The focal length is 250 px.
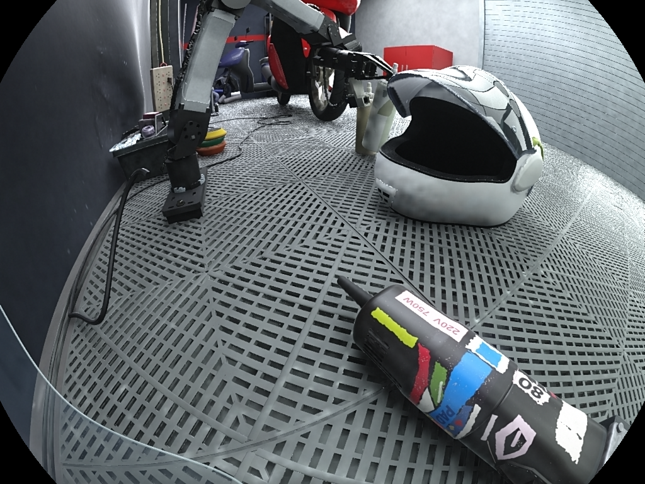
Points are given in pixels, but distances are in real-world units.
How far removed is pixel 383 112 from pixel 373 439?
567mm

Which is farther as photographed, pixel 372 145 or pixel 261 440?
pixel 372 145

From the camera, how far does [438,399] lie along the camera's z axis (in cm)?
11.3

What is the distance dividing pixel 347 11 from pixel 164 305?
1.463 m

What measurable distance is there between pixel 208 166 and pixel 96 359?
1.766ft

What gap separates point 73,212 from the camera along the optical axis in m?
0.300

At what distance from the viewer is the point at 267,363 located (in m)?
0.183

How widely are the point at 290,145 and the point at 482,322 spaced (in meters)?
0.708

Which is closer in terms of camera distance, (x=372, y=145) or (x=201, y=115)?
(x=201, y=115)

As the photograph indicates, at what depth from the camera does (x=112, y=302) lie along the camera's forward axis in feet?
0.715

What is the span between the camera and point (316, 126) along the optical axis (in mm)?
1008

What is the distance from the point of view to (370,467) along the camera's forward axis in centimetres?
11.8

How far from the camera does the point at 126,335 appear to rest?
0.614 ft

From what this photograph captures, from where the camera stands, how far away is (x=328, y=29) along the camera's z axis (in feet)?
1.354

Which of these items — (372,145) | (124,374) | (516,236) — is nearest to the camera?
(124,374)

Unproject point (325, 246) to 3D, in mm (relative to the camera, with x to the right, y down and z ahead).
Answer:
(4, 5, 311)

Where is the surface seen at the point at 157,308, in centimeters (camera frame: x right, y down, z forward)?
(-18.2, 7.3, 22.5)
